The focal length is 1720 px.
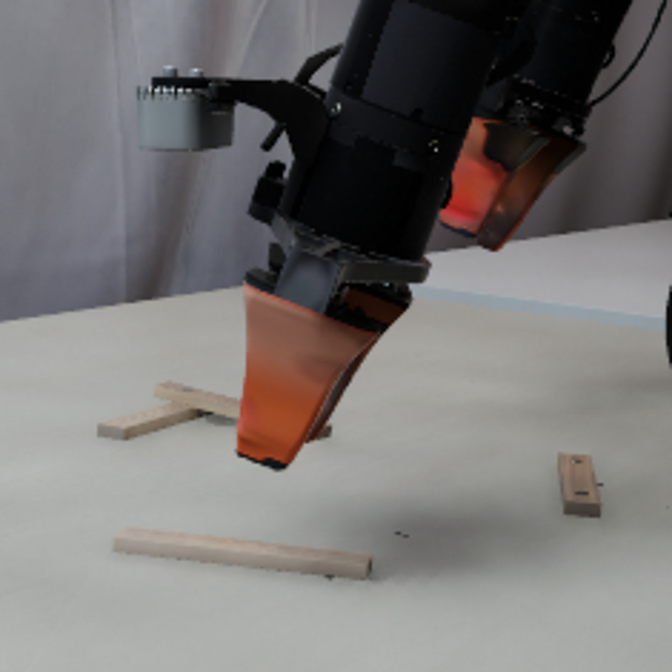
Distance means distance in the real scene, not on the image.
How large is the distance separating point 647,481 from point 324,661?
361mm

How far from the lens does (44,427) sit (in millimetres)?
955

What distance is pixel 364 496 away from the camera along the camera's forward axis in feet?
2.78

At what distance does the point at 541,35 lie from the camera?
953mm

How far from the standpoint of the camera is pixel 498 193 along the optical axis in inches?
37.63

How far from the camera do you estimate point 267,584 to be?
69.2cm

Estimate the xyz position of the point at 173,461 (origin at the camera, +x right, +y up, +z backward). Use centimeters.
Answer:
(-8.5, -6.6, -89.4)

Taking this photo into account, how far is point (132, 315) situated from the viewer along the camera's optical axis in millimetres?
1382

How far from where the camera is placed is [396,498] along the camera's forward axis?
84.7cm

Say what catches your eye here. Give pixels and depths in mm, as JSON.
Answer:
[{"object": "brown wooden stick", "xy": [579, 484], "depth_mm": 871}, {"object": "plain light wooden stick", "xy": [158, 421], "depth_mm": 964}, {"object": "plain pale wooden stick", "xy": [213, 553], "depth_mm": 715}]

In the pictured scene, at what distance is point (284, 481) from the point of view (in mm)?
867

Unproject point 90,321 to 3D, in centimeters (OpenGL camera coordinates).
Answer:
(-19.1, 1.1, -133.9)
